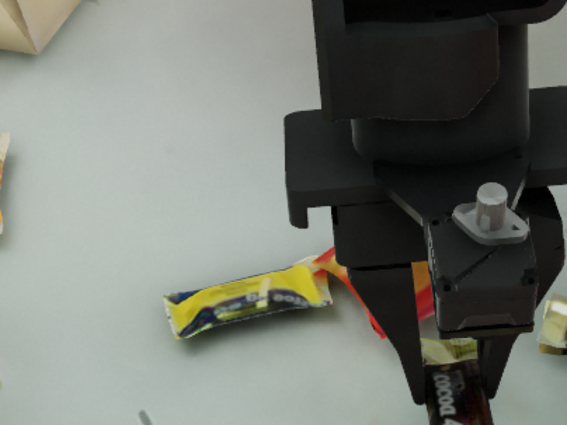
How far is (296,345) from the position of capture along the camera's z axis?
0.53m

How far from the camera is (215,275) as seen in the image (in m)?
0.56

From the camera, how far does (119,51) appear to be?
0.68 m

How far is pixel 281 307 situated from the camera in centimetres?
53.9

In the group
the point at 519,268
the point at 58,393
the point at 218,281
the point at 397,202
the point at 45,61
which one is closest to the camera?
the point at 519,268

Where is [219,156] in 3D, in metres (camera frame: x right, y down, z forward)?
(-0.031, -0.027, 0.618)

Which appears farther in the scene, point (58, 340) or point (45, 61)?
point (45, 61)

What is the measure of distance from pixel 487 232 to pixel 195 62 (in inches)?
14.40

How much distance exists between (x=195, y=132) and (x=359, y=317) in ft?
0.48

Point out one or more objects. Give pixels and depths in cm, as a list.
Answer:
- beige box (16, 9): 68.0 cm

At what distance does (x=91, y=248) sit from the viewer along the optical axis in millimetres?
583

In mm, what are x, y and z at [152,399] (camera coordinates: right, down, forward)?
(-53, 76, 520)

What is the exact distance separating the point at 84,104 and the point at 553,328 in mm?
272

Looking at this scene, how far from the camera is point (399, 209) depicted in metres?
0.40

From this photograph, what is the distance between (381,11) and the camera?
0.38 meters

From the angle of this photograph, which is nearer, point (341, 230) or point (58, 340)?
point (341, 230)

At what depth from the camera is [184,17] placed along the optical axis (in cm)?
70.0

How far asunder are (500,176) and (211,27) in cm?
33.8
